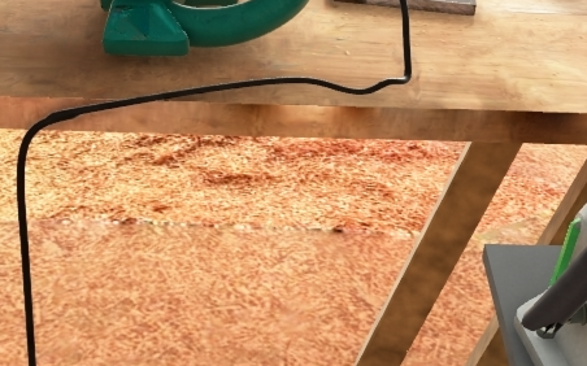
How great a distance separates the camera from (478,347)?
132.1cm

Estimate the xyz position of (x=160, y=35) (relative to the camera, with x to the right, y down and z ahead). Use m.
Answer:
(-0.107, -0.118, 0.935)

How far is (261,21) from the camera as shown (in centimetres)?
95.2

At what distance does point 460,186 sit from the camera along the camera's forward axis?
57.07 inches

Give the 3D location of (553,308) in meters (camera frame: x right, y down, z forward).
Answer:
(0.145, 0.070, 0.660)

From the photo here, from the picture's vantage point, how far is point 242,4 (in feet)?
3.123

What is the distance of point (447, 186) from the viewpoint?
1.479m

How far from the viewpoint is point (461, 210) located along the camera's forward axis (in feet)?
4.822

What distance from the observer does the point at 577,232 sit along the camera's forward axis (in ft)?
2.296

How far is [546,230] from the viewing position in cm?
119.6

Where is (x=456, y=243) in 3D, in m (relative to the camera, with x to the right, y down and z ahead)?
(0.207, 0.077, 1.500)

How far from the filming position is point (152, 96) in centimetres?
91.2
